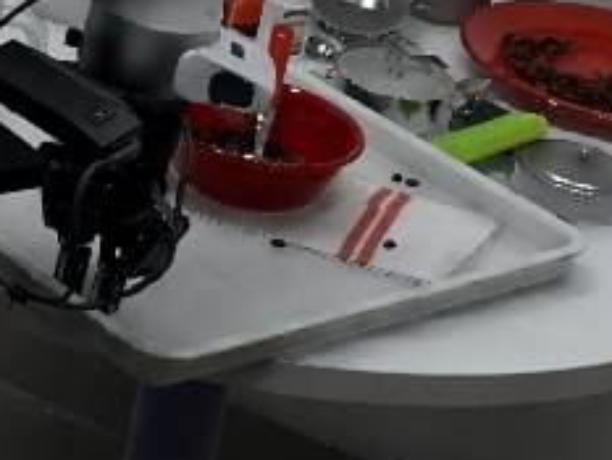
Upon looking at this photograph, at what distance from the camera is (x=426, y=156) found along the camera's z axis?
247.9cm

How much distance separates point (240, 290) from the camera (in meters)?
2.254

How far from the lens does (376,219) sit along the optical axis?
94.39 inches

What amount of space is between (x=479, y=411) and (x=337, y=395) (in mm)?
1086

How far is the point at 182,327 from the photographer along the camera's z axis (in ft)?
7.170

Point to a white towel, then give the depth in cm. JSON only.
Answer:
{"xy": [387, 214], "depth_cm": 241.0}

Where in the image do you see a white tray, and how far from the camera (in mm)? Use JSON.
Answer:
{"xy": [203, 303], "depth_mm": 2224}

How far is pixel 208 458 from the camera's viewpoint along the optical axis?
2.716 m

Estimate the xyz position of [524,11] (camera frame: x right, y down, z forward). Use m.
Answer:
(0.194, -0.194, 2.825)

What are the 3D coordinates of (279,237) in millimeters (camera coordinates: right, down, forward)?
(-19, 6, 2335)

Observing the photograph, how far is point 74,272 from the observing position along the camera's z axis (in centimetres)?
197.9

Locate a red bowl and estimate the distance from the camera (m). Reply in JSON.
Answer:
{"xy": [292, 124], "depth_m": 2.447}

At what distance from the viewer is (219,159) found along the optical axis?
91.31 inches

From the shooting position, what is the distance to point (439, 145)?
2514 mm

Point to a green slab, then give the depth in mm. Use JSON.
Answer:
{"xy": [489, 143], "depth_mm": 2519}
